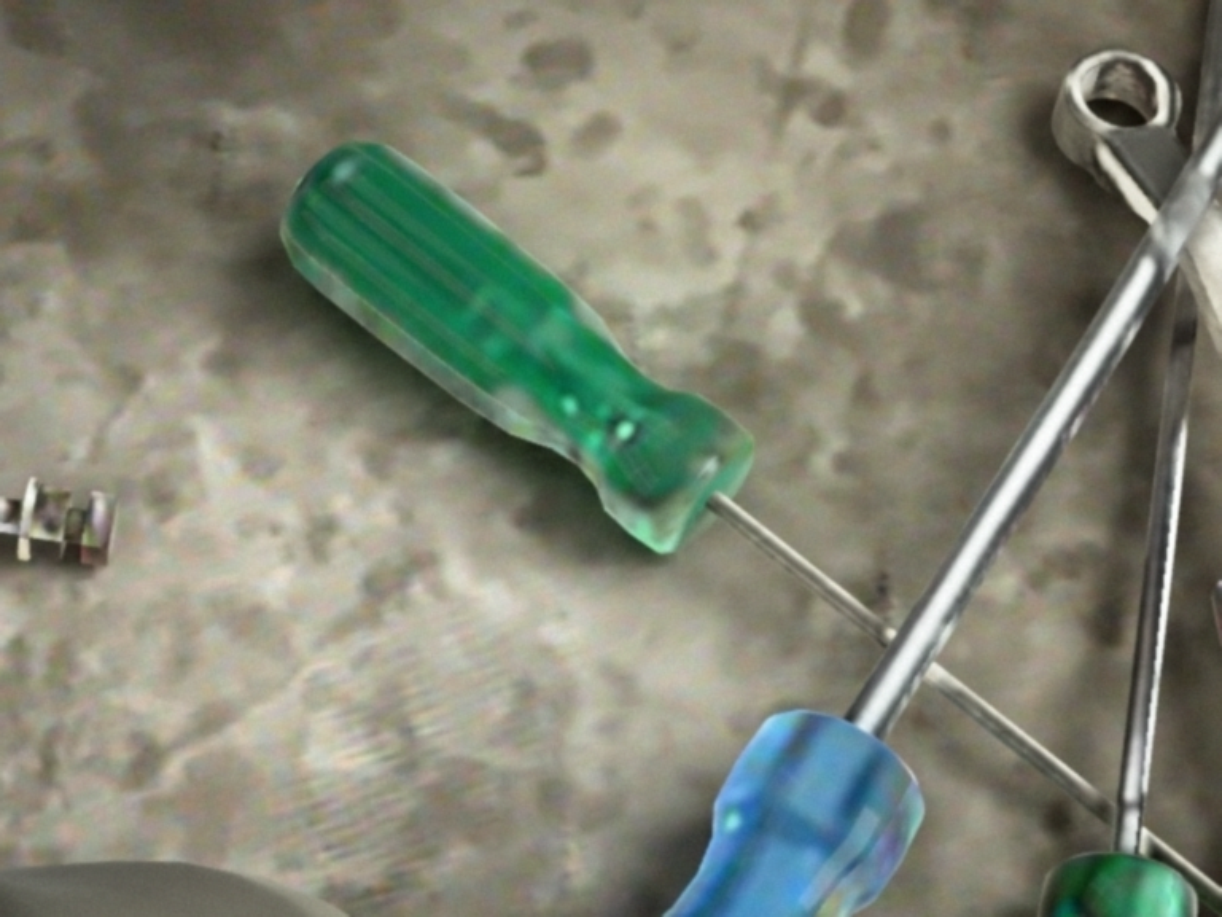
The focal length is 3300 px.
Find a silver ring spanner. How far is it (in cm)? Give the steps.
Location: (1114, 155)
Opposite edges: (1090, 172), (1166, 70)
Span in pixels = √((1166 - 1090)² + (172 - 70)²) = 127 px
Physical span ≈ 2.5 cm
Depth = focal length · physical span / span in pixels = 3300 · 2.5 / 127 = 65.0 cm
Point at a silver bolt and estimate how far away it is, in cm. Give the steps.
Location: (45, 508)
Opposite edges: (54, 558), (60, 487)
Span in pixels = √((60 - 54)² + (558 - 487)²) = 71 px
Physical span ≈ 1.2 cm
Depth = focal length · physical span / span in pixels = 3300 · 1.2 / 71 = 55.8 cm
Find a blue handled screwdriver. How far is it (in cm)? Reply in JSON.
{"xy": [778, 819], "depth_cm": 52.2}
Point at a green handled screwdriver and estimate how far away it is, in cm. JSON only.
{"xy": [1100, 879], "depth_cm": 52.9}
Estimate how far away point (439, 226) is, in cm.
58.3
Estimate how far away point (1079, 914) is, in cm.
52.8
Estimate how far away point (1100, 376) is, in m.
0.585
